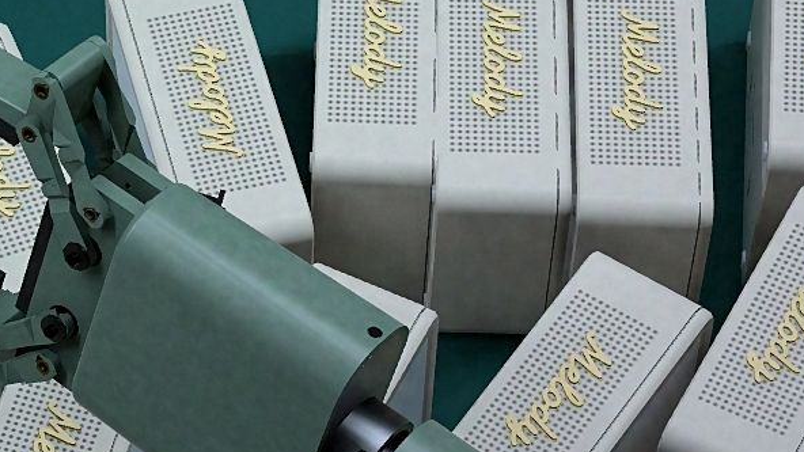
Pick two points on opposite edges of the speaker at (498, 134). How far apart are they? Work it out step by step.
Real size ≈ 5.2 cm
Endpoints: (438, 132), (570, 137)
Size in pixels = sqrt((570 - 438)^2 + (137 - 132)^2) = 132 px
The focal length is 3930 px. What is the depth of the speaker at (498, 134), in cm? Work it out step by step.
Depth = focal length * real size / size in pixels = 3930 * 5.2 / 132 = 154.8 cm
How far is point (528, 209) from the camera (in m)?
1.546
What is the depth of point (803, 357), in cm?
149.5
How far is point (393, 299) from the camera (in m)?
1.518
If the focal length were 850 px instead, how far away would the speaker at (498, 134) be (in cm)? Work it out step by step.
Depth = focal length * real size / size in pixels = 850 * 5.2 / 132 = 33.5 cm
